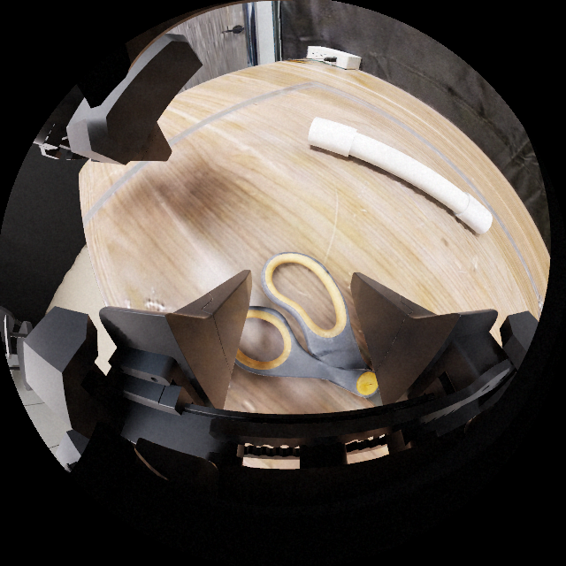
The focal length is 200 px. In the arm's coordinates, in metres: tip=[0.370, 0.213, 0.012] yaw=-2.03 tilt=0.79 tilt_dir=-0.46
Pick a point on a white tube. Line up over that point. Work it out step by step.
White tube: at (337, 139)
Spot straight below the gripper: (298, 290)
Gap right in the picture ≈ 0.040 m
Gap up in the picture ≈ 0.145 m
Picture right, in the arm's axes = (cos(yaw), sin(yaw)) = (cos(-2.03), sin(-2.03)) = (-0.443, -0.896)
Picture up, in the arm's axes = (-sin(yaw), cos(yaw)) = (0.896, -0.443)
Move = gap right × picture right + gap up × picture up = 0.040 × (-0.443, -0.896) + 0.145 × (0.896, -0.443) = (0.112, -0.100) m
Target = tip + move = (0.370, 0.213) + (0.112, -0.100) = (0.482, 0.113) m
Distance to move = √(0.112² + (-0.100)²) = 0.150 m
Already lined up (within 0.02 m)? 0.150 ≥ 0.02, so no
